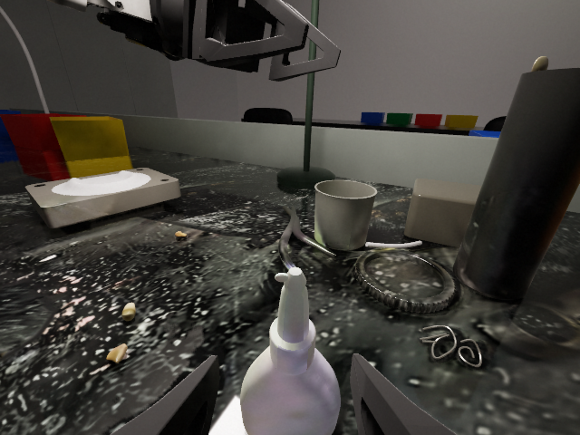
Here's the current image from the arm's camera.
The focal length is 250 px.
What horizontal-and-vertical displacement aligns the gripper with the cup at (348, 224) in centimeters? Go 6 centimetres to the right and 2 centimetres up.
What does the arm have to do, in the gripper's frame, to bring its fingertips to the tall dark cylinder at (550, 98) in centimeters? Approximately 15 centimetres to the right, 12 centimetres up and 7 centimetres forward.
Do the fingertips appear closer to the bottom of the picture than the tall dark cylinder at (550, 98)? Yes.
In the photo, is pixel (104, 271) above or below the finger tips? In the photo, pixel (104, 271) is above the finger tips.
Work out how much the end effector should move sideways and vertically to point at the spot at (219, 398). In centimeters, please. Jog 3 centimetres to the left and 3 centimetres down.
